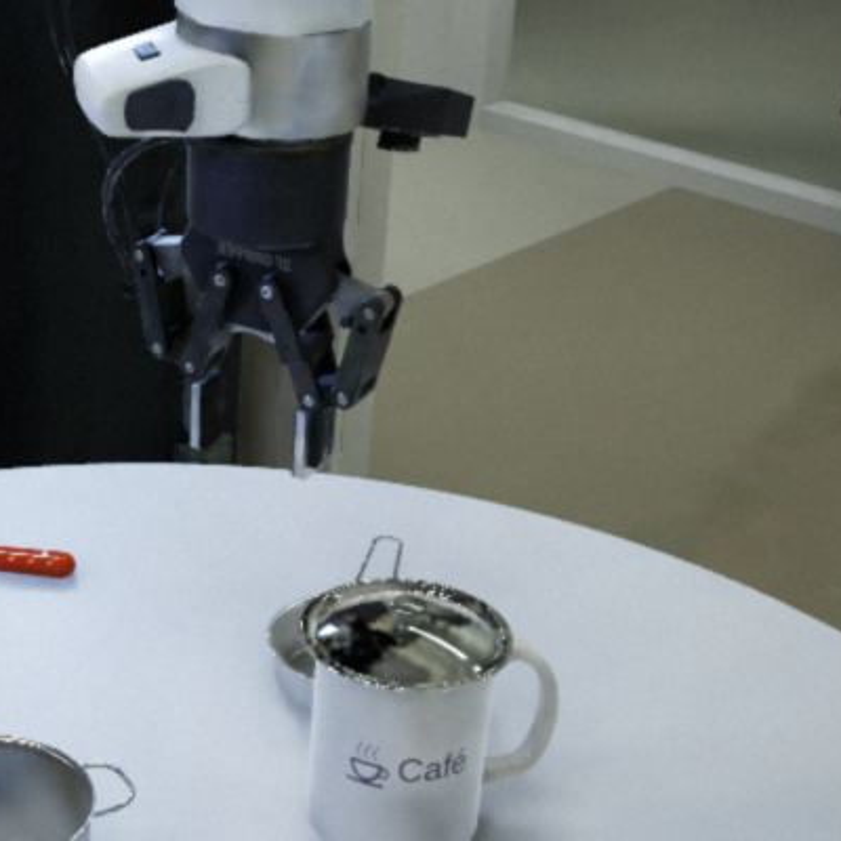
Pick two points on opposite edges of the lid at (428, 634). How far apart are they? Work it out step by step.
True size ≈ 9.7 cm
Endpoints: (300, 634), (513, 634)
Apparent size = 513 − 300 = 213 px
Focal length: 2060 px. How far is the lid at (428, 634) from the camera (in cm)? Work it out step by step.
Depth = focal length × true size / apparent size = 2060 × 9.7 / 213 = 93.8 cm
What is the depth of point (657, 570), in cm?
120.4
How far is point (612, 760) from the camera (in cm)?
102.8
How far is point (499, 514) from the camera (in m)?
1.26
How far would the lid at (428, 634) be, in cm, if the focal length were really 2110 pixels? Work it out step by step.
Depth = focal length × true size / apparent size = 2110 × 9.7 / 213 = 96.1 cm
